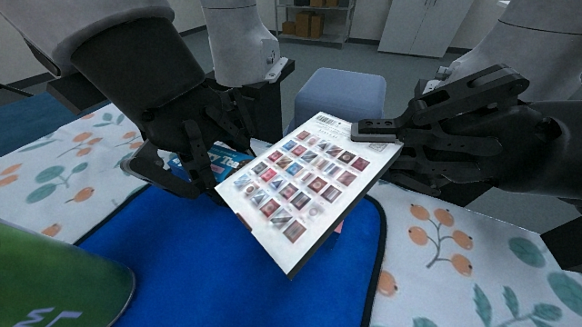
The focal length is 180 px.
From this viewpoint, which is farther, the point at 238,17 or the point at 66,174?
the point at 238,17

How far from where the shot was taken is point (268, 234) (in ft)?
0.402

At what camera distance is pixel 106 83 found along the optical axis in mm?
122

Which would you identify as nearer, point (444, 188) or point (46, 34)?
point (46, 34)

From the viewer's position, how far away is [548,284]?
174 mm

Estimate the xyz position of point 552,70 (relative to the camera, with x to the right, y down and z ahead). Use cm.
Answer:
(31.4, -11.2, 21.7)

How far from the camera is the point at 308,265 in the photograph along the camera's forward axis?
0.184 metres

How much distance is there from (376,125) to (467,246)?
6.90 inches

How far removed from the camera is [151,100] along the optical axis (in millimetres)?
131

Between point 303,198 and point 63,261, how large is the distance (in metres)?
0.162

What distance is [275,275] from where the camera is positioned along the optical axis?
17.9 centimetres

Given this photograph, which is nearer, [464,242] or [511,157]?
[511,157]

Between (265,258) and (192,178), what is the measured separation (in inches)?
4.44

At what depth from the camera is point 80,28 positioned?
0.330 feet

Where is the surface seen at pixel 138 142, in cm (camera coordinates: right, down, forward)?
(-27.1, -3.8, 32.1)

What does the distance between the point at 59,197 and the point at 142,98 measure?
0.257m

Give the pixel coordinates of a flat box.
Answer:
[306,200]

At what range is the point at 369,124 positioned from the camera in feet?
0.550
